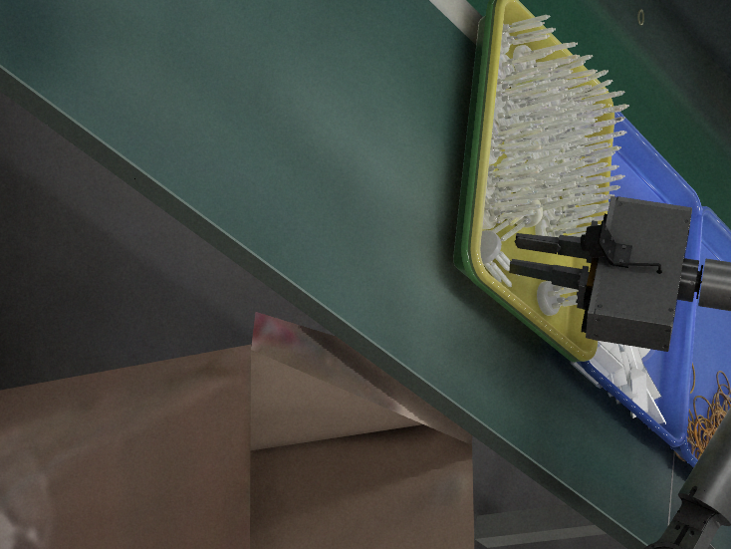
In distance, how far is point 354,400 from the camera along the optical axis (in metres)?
2.341

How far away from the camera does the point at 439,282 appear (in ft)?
7.629

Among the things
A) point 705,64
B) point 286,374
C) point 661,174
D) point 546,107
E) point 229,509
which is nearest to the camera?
point 229,509

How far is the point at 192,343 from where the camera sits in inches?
125.72

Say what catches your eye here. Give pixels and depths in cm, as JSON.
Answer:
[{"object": "green tray", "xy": [463, 265], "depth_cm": 230.9}]

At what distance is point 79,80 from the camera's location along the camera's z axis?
1.905 metres

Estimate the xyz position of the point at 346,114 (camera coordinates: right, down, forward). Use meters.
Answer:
(-0.019, -0.154, 2.233)

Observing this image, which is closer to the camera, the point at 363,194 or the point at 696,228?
the point at 363,194

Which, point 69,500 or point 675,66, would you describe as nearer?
point 69,500

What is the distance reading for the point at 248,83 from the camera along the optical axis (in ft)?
6.907

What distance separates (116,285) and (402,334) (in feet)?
2.959

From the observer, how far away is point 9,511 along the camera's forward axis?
2244 millimetres

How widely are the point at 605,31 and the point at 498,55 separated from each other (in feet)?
1.913

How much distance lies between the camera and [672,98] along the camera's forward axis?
10.146 ft

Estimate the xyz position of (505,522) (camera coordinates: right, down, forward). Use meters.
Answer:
(0.222, 0.394, 3.702)

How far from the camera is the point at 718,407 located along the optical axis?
2.801 m

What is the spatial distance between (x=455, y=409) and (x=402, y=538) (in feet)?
0.621

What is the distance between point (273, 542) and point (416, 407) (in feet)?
0.966
